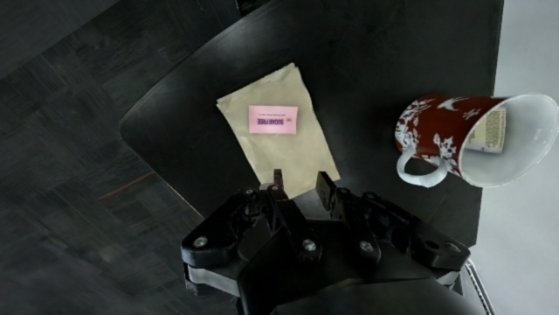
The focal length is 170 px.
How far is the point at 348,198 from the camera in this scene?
0.394 ft

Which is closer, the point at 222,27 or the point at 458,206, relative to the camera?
the point at 458,206

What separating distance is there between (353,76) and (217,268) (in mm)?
243

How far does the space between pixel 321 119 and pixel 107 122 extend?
5.040 ft

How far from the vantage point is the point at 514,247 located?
1.05 meters

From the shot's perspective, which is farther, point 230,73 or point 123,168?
point 123,168

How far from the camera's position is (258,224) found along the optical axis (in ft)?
0.95

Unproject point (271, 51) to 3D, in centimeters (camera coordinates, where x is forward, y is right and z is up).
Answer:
(20.5, -1.0, 12.7)

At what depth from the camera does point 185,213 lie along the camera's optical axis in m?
1.44

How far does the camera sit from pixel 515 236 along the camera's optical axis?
1.01 m

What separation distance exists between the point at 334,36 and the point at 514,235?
5.455 ft

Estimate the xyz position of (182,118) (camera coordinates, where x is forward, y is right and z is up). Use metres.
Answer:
(0.224, -0.127, 0.051)

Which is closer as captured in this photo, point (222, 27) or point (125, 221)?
point (222, 27)

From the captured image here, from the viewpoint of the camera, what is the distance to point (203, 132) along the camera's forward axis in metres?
0.23

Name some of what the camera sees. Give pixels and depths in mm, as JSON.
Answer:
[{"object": "maroon mug", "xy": [431, 129], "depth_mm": 194}, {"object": "pink sugar-free packet", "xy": [280, 115], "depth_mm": 222}, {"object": "brown paper", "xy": [307, 150], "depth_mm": 243}]

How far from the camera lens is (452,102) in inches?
7.46

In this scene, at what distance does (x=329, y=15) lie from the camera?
0.645 feet

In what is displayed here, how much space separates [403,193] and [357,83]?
198 mm
